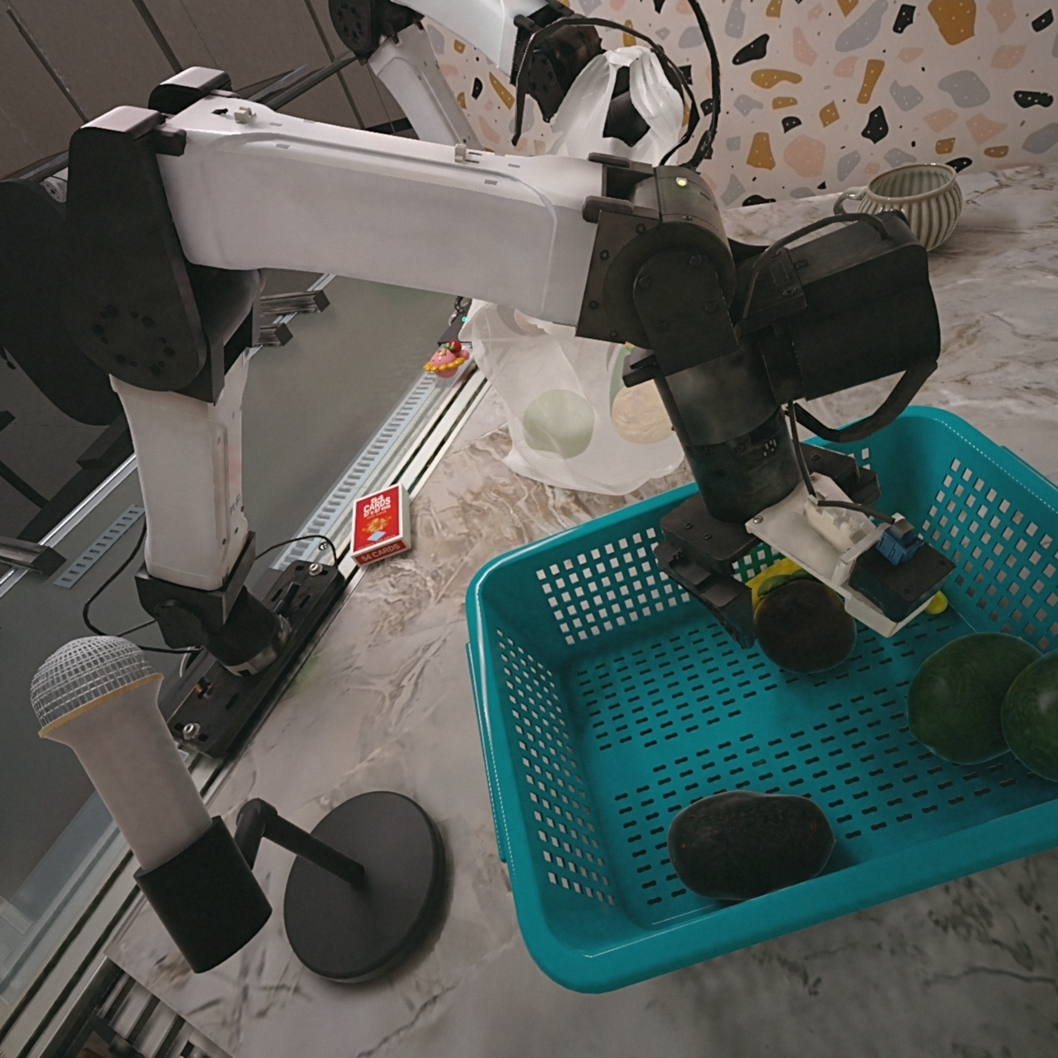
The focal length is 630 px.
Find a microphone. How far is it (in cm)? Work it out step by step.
Position in the image: (129, 736)
Opposite edges: (57, 649), (201, 834)
Span in pixels = √((201 − 57)² + (834 − 649)²) = 234 px
Real span ≈ 10.3 cm
Distance = focal length × real span ÷ span in pixels = 630 × 10.3 ÷ 234 = 27.7 cm
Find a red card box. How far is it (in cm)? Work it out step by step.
Position in the image: (379, 514)
Opposite edges: (351, 535), (409, 513)
Span in pixels = √((409 − 351)² + (535 − 513)²) = 62 px
Real span ≈ 6.6 cm
Distance = focal length × real span ÷ span in pixels = 630 × 6.6 ÷ 62 = 67.1 cm
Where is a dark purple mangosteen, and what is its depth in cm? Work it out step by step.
Position in the image: (816, 616)
Opposite edges: (790, 574), (817, 672)
Span in pixels = √((817 − 790)² + (672 − 574)²) = 102 px
Real span ≈ 6.7 cm
Distance = focal length × real span ÷ span in pixels = 630 × 6.7 ÷ 102 = 41.4 cm
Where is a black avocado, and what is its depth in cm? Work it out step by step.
Position in the image: (747, 847)
Opposite edges: (672, 867), (825, 816)
Span in pixels = √((825 − 672)² + (867 − 816)²) = 161 px
Real span ≈ 8.8 cm
Distance = focal length × real span ÷ span in pixels = 630 × 8.8 ÷ 161 = 34.4 cm
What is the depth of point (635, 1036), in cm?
33.5
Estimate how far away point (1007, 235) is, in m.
0.698
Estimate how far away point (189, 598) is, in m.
0.478
